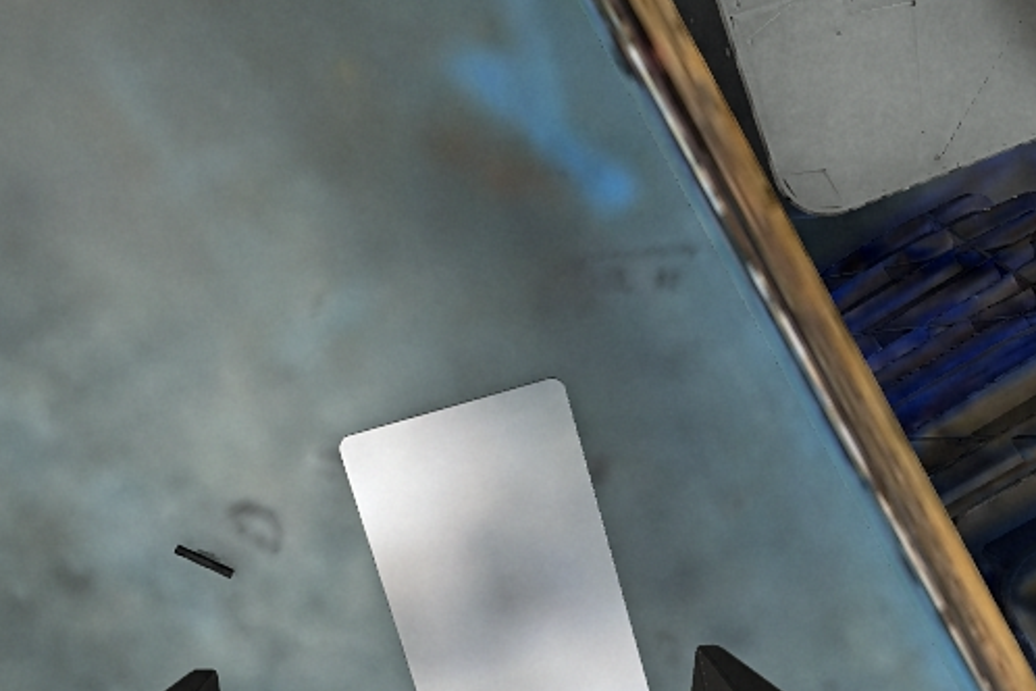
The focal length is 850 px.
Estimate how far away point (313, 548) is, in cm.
18.9
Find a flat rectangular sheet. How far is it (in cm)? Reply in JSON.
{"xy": [485, 538], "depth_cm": 18.7}
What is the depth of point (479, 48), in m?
0.17
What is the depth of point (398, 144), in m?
0.18
